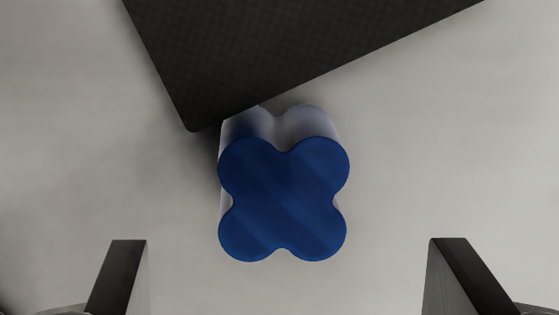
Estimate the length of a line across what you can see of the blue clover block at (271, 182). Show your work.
True size ≈ 3.3 cm
Opposite edges: (221, 183), (345, 182)
Apparent size = sqrt((345 - 221)^2 + (183 - 182)^2) = 124 px
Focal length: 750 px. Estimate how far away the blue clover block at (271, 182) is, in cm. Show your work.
Depth = focal length * true size / apparent size = 750 * 3.3 / 124 = 20.0 cm
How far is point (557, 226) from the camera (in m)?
0.25
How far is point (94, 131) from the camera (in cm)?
23.9
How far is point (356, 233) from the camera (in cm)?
25.2
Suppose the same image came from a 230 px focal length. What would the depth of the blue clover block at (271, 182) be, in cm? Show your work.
Depth = focal length * true size / apparent size = 230 * 3.3 / 124 = 6.1 cm
